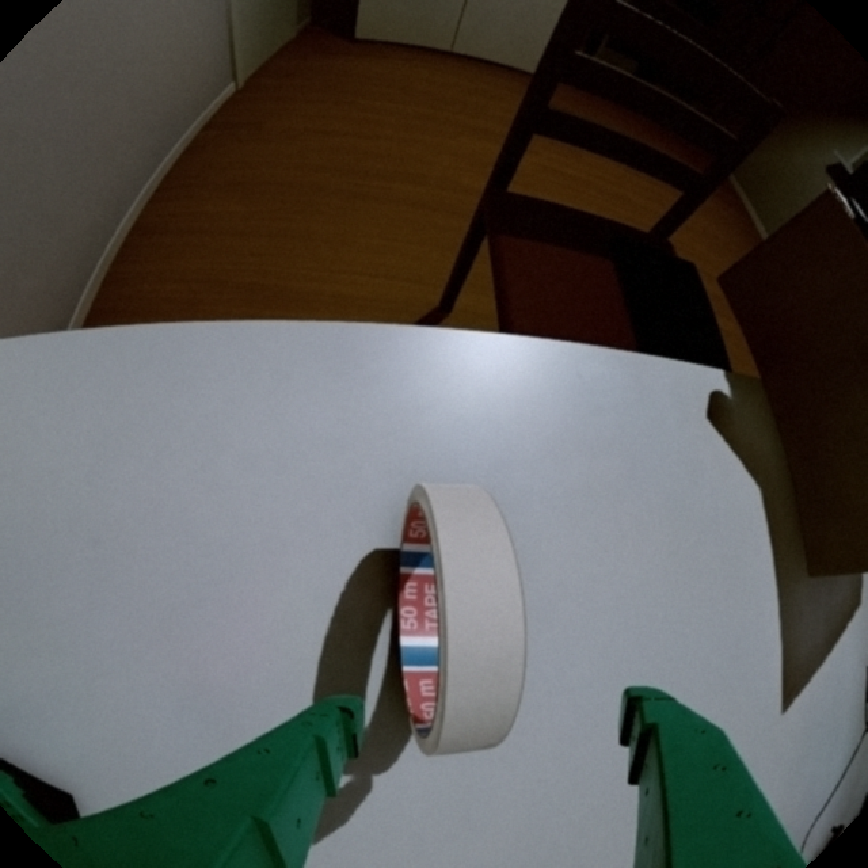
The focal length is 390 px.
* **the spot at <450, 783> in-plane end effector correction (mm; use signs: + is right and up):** (+8, -110)
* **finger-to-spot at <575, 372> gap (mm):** 193
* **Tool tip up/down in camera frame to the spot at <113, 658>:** down
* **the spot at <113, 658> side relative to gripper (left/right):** left
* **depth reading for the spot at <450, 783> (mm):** 139
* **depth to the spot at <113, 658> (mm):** 122
